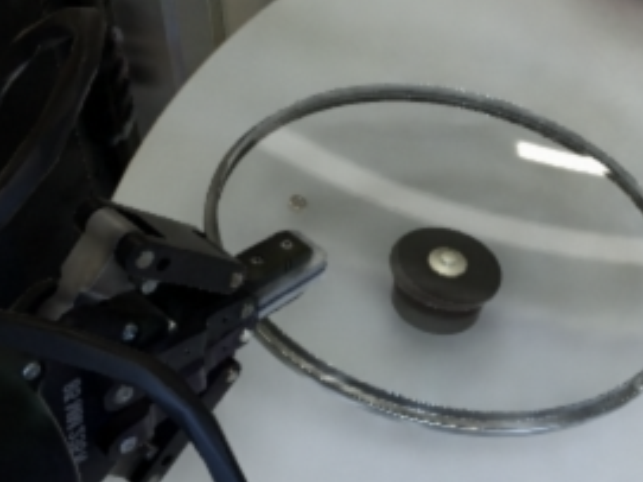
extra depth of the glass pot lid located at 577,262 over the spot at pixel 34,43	297 millimetres.
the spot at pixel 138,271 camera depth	300 millimetres.
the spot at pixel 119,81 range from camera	1027 millimetres.
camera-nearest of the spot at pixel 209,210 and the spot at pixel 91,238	The spot at pixel 91,238.
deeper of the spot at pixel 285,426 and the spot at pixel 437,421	The spot at pixel 285,426.
